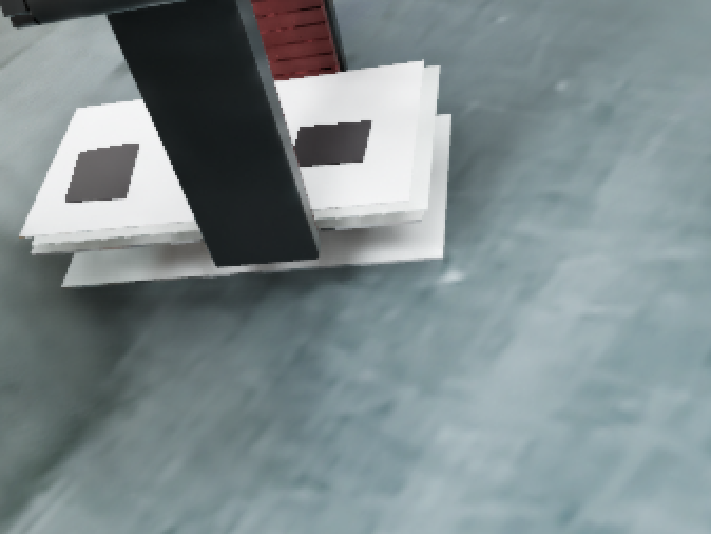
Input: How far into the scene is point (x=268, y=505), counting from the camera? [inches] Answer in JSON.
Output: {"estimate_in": 7.7}
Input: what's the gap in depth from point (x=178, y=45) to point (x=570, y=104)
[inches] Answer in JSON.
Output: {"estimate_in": 3.1}
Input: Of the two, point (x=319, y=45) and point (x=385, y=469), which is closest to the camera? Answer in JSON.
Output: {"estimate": "point (x=385, y=469)"}
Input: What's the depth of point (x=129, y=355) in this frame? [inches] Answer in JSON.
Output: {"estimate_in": 9.1}
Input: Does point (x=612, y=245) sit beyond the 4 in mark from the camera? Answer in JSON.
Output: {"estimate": true}
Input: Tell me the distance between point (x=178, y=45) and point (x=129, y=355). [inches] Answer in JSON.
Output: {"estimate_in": 3.0}
